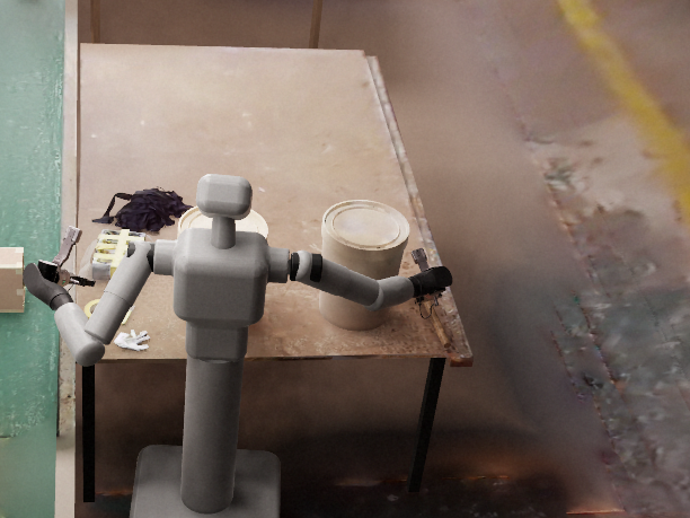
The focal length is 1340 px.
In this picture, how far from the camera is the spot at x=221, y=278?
3.69 meters
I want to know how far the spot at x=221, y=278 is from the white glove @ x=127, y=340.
0.63 meters
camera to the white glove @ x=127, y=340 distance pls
4.18 meters
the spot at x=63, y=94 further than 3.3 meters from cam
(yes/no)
yes
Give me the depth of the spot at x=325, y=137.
5.33 meters
